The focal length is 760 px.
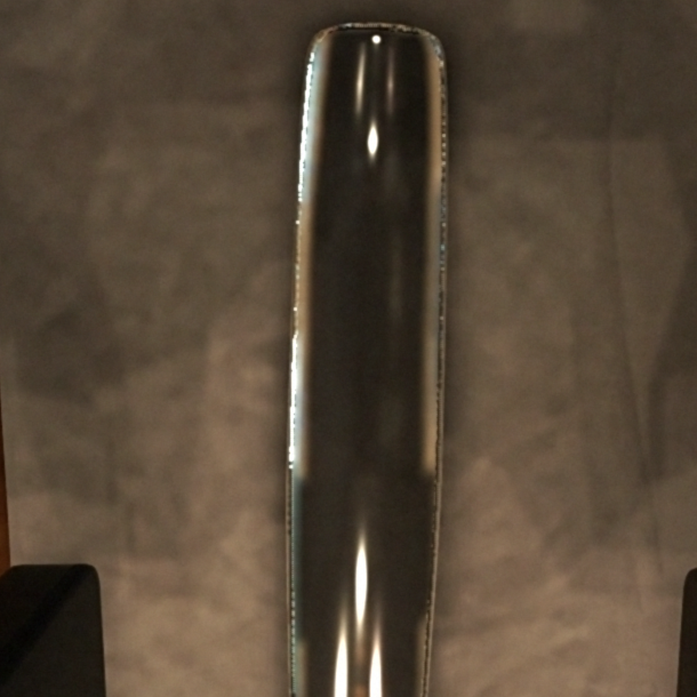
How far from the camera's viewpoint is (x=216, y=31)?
0.077 meters

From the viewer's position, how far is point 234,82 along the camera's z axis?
78mm

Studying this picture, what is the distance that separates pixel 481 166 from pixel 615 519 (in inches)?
1.69

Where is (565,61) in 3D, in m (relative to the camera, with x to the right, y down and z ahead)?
(0.023, -0.030, 0.077)

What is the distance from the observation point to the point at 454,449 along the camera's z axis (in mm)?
85

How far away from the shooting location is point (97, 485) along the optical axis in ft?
0.282

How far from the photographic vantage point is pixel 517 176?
3.13 inches

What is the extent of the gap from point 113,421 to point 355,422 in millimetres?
28

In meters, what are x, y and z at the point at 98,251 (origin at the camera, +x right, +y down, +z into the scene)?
(-0.027, -0.010, 0.081)

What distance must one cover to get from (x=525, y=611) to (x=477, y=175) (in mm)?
50

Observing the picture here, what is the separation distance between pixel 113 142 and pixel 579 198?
50 millimetres

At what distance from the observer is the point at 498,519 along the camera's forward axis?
3.42 inches

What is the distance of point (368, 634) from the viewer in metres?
0.078

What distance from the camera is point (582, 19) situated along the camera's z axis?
0.251 ft
